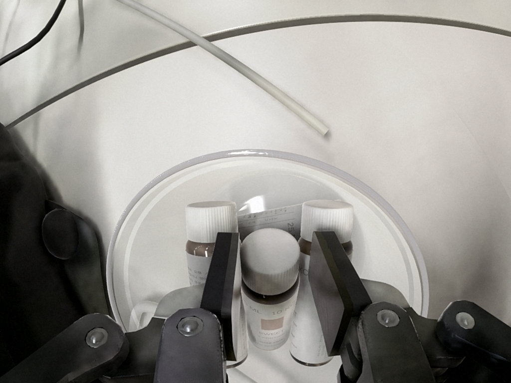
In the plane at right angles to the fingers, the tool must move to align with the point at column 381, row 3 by 2.7 in to the right and 4.7 in up.
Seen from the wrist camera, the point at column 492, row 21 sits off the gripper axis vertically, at 5.1 in up.
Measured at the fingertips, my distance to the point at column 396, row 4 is 6.3 in.
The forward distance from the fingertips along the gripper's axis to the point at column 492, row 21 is 2.3 in.
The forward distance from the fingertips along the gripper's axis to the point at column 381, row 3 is 2.8 in.
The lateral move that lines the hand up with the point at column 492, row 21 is 6.2 in to the right.
